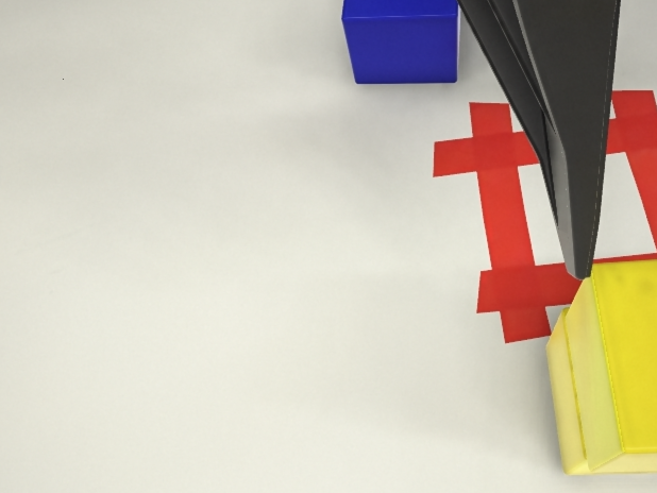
Tell me the distance between the camera and the blue block located at (406, 6).
around 11.7 inches
Estimate how far from the lens pixel (291, 394) is.
around 11.5 inches
In terms of distance to the camera, which is greater: pixel (483, 65) or pixel (538, 412)?
pixel (483, 65)
Depth to pixel (650, 197), please.
around 11.7 inches
Is pixel (553, 205) more than 11 inches from where the picture was taken?
no
